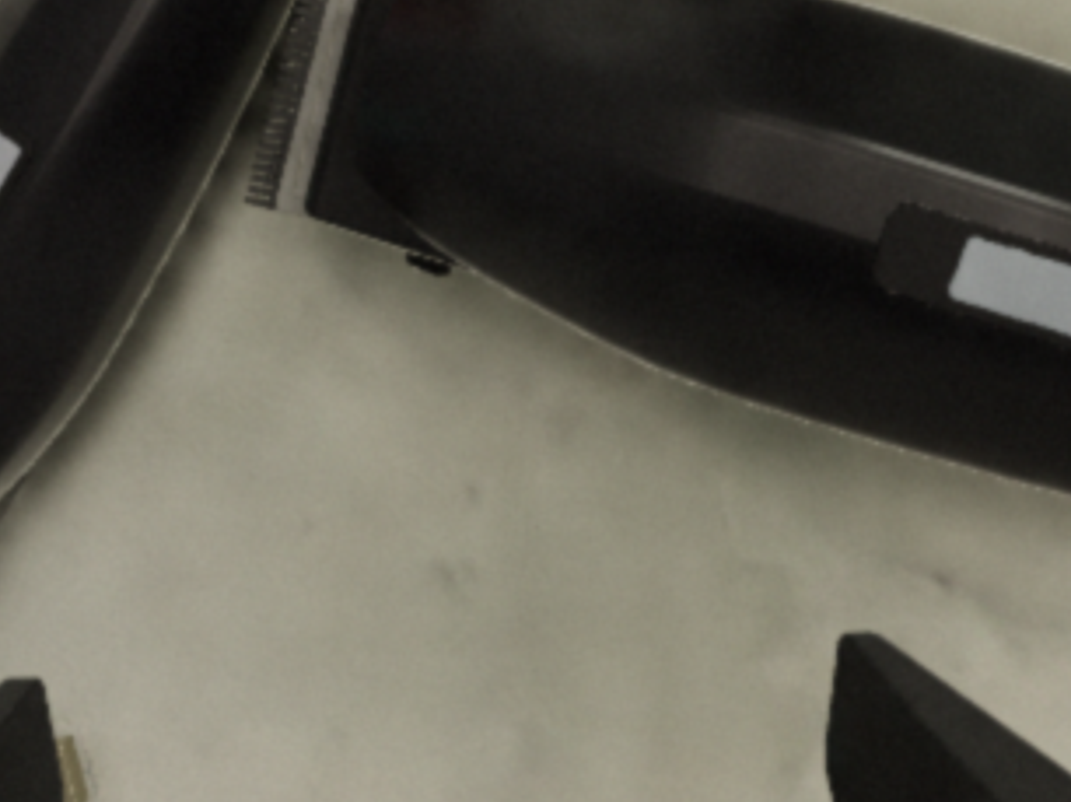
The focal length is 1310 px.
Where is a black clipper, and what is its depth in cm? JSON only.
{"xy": [638, 120], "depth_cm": 14.4}
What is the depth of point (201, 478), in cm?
21.5
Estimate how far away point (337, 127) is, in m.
0.17
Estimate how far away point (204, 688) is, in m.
0.22
